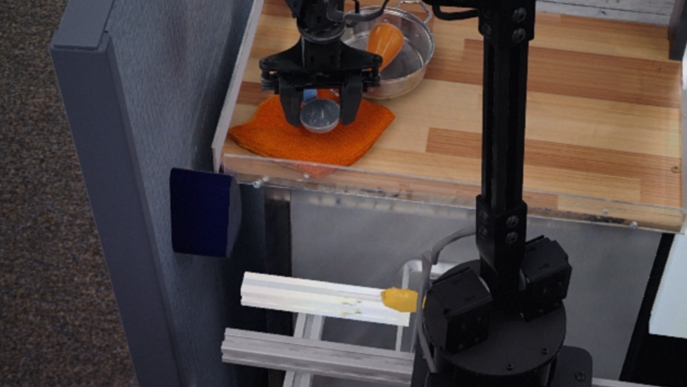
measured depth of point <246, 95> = 4 ft
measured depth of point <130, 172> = 3 ft
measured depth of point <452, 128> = 4 ft
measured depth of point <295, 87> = 4 ft
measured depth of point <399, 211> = 4 ft
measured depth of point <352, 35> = 4 ft
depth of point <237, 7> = 5 ft
